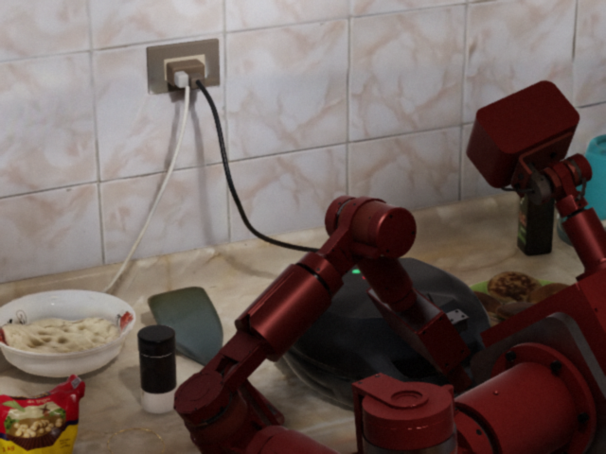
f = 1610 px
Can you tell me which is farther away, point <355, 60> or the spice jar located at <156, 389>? Point <355, 60>
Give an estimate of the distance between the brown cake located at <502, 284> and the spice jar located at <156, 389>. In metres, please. 0.61 metres
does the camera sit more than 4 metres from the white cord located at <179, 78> Nope
